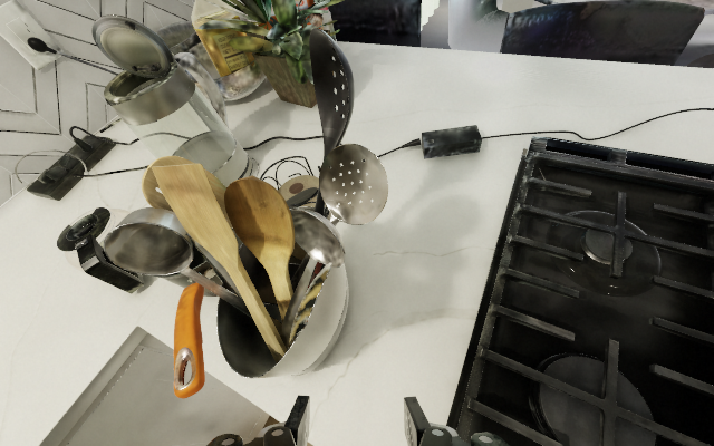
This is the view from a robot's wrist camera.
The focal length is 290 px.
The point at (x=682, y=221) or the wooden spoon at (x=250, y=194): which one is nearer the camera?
the wooden spoon at (x=250, y=194)

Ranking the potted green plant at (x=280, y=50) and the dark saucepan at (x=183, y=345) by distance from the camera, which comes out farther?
the potted green plant

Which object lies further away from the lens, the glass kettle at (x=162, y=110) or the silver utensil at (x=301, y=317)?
the glass kettle

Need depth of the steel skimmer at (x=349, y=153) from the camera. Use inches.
11.7 inches

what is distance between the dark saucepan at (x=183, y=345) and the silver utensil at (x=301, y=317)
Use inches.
6.6 inches

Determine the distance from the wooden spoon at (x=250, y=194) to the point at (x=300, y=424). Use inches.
6.7 inches

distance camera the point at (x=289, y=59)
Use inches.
24.0 inches

